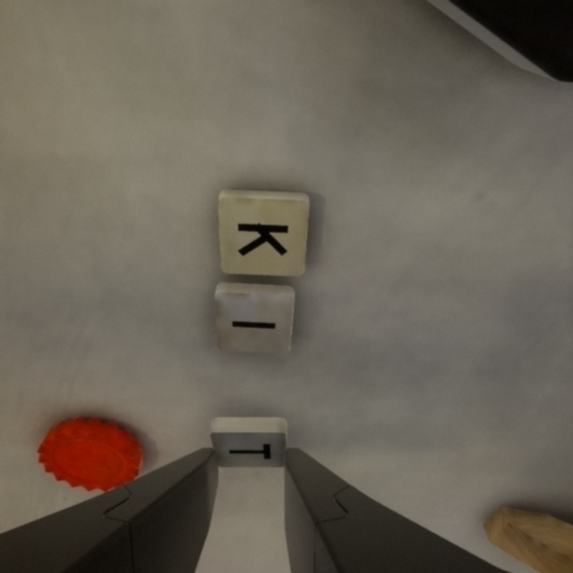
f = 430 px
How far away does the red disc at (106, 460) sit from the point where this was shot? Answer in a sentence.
The camera is 14.1 centimetres from the red disc at (106, 460).
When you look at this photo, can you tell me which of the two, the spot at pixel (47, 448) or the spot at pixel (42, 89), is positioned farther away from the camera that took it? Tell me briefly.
Probably the spot at pixel (47, 448).
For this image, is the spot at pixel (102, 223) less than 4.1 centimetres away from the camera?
no
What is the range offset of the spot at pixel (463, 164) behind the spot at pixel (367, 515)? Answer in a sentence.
I'd say 2.3 centimetres.
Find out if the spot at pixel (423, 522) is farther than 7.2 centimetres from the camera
yes
